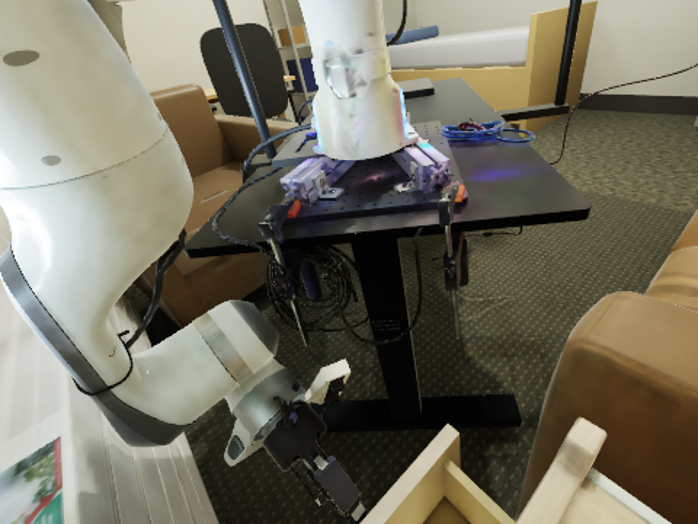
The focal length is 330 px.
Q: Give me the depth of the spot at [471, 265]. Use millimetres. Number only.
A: 1512
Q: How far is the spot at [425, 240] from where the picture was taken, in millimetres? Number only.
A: 1765
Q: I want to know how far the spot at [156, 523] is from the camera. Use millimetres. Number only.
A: 502
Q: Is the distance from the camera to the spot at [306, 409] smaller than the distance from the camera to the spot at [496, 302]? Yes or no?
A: Yes.
